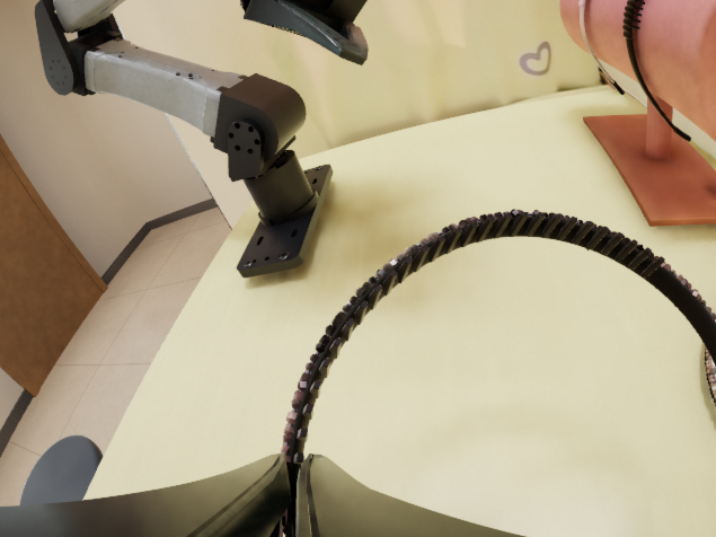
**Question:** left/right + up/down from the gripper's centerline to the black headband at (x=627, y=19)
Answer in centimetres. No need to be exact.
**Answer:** 23 cm right, 23 cm up

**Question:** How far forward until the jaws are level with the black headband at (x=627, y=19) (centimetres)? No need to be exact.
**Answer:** about 10 cm

